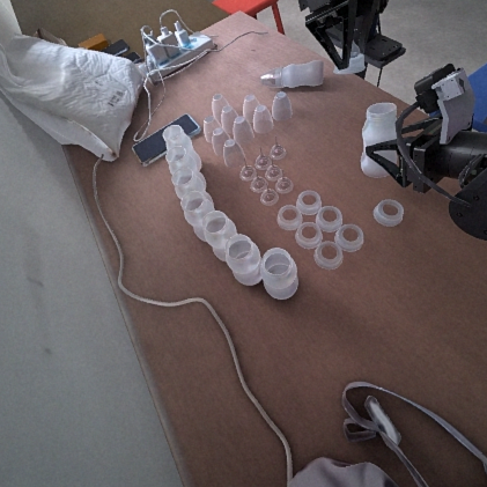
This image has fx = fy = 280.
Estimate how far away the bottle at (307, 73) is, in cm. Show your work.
Physical size ≈ 9.1 cm
Edges: (282, 75), (323, 72)
Size in pixels = √((323 − 282)² + (75 − 72)²) = 41 px
Depth = focal length × physical size ÷ size in pixels = 280 × 9.1 ÷ 41 = 62.1 cm
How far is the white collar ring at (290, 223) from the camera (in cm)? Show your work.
Physical size ≈ 4.4 cm
Edges: (289, 205), (289, 230)
Size in pixels = 230 − 205 = 25 px
Depth = focal length × physical size ÷ size in pixels = 280 × 4.4 ÷ 25 = 49.3 cm
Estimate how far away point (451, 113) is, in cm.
30.5
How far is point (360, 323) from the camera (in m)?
0.389
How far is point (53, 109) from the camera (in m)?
0.573
